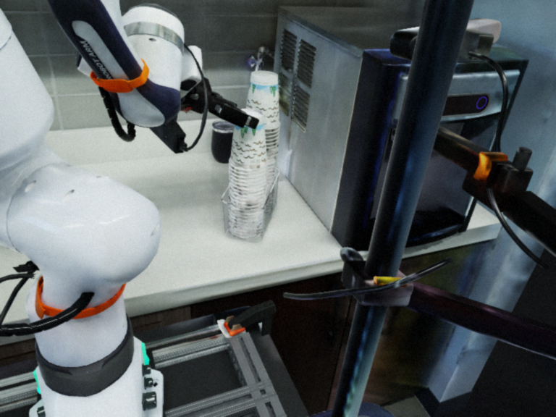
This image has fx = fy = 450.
### distance from camera to the container located at (236, 218)? Reply in plain English.
It's 1032 millimetres away.

### What's the distance from my viewpoint to the surface at (533, 142)? Reply in plain English.
Close to 1115 millimetres.

### Hey, which is nearer the camera, the surface at (329, 51) or the surface at (386, 210)? Reply in plain English.
Closer: the surface at (386, 210)

### As seen in the photo, which lies farther from the camera: the surface at (255, 281) or the surface at (153, 39)? Reply in plain English.
It would be the surface at (255, 281).

### From where this photo was taken, how far away is the surface at (52, 341)? Reply in plain English.
Estimated at 526 millimetres.

### Give the depth of the surface at (447, 365) relative to the camera. Reply in plain English.
About 1542 millimetres.

